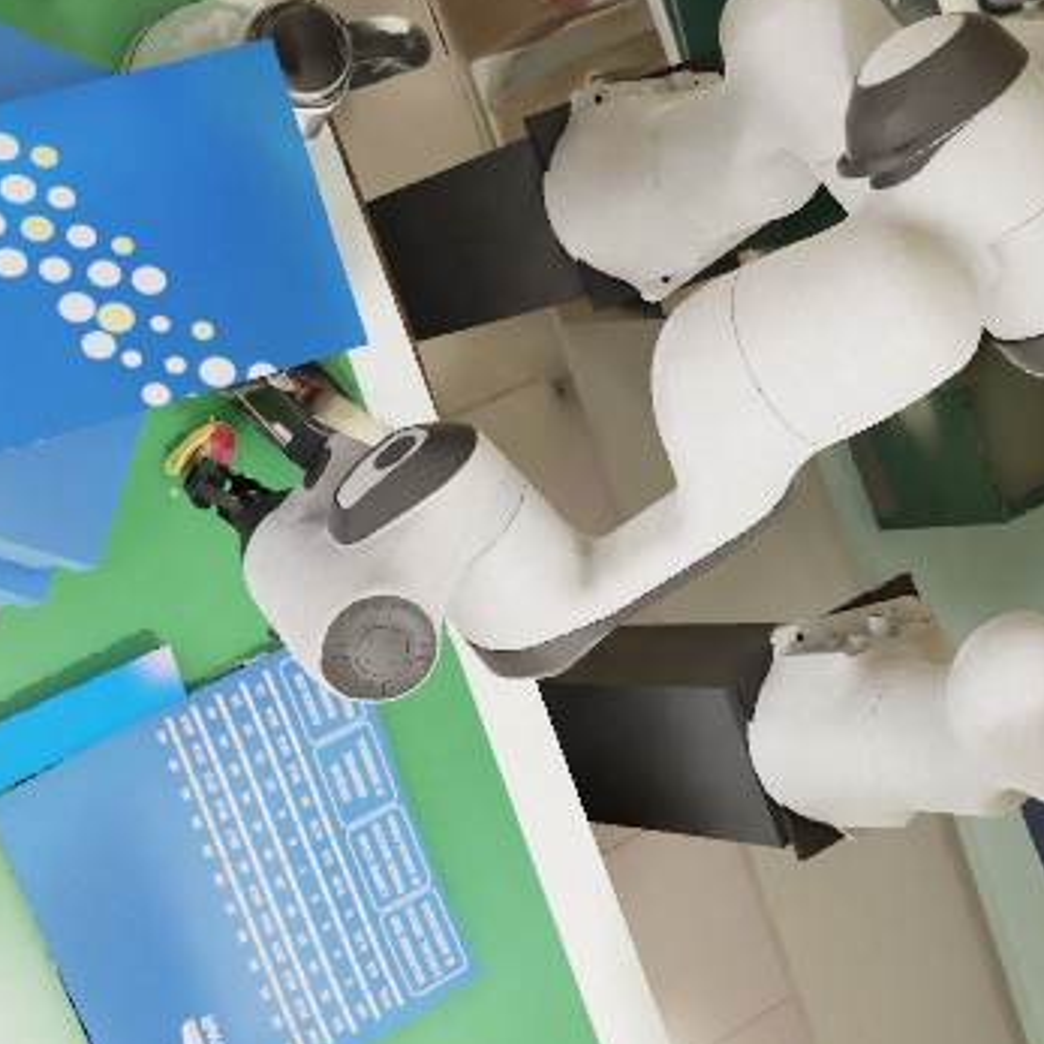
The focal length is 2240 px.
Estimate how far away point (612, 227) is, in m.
1.786
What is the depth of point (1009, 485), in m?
2.430
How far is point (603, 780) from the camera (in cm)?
205.5
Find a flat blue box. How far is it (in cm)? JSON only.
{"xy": [305, 916], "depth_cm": 172.3}
